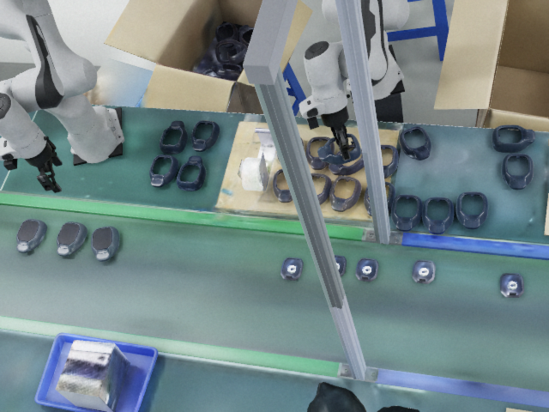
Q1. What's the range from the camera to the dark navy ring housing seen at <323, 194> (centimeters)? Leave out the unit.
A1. 233

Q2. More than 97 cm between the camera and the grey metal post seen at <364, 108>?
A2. yep

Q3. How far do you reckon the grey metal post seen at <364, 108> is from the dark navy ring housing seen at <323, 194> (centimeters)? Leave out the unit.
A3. 65

